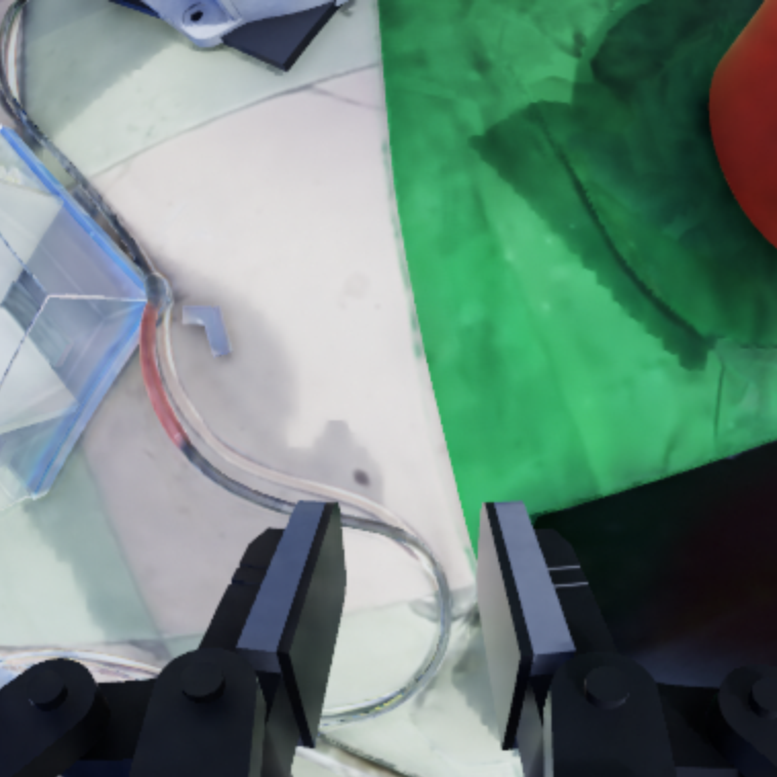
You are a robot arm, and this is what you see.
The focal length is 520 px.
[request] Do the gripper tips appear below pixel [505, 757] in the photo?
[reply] No.
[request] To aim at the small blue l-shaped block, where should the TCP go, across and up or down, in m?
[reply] 0.120 meters to the left and 0.009 meters up should do it.
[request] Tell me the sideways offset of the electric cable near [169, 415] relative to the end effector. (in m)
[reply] Close to 0.107 meters to the left.
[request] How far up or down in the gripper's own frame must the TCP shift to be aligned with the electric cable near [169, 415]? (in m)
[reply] The up/down move of the end effector in its own frame that lines it up with the electric cable near [169, 415] is 0.022 meters down.
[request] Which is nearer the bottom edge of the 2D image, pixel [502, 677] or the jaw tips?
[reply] Pixel [502, 677] is closer to the bottom edge than the jaw tips.
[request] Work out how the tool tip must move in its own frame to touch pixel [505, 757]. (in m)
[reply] Looks like 0.061 meters to the right, 0.290 meters down and 0.125 meters forward.
